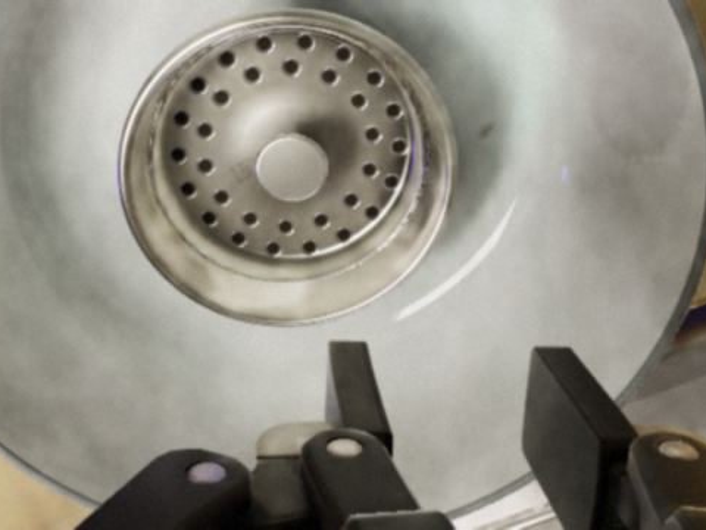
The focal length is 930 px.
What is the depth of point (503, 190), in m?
0.254
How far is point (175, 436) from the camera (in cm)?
25.4
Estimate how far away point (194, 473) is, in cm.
11.6
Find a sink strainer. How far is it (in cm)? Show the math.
Position in the image: (321, 183)
Edges: (117, 167), (457, 167)
Size in pixels = 457 - 117 = 340 px
Actual size ~ 8.1 cm
Distance from the camera = focal length * actual size / size in pixels = 930 * 8.1 / 340 = 22.2 cm
